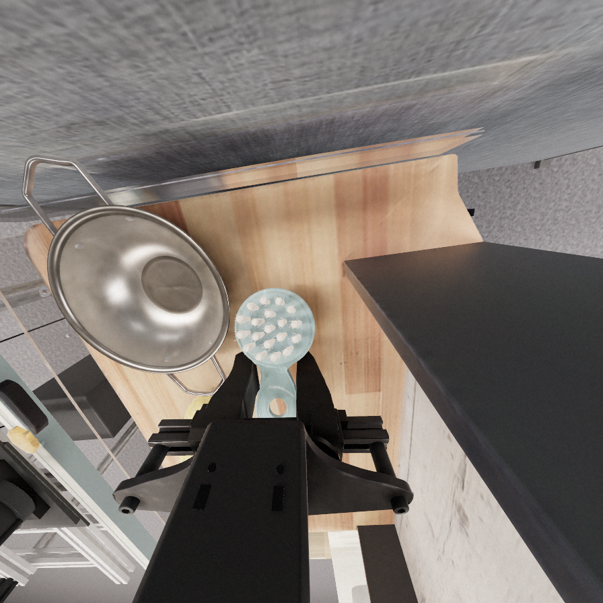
lens-to-silver metal bowl at [151, 276] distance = 14.0 cm
the light blue brush at [269, 315] distance from viewpoint = 9.4 cm
depth to the spot at pixel [273, 206] = 12.7 cm
the spot at pixel [313, 204] range from camera = 12.6 cm
the spot at pixel [19, 454] z-depth = 20.7 cm
the spot at pixel [373, 378] depth estimate = 17.4 cm
viewer distance to the spot at pixel [232, 325] = 15.6 cm
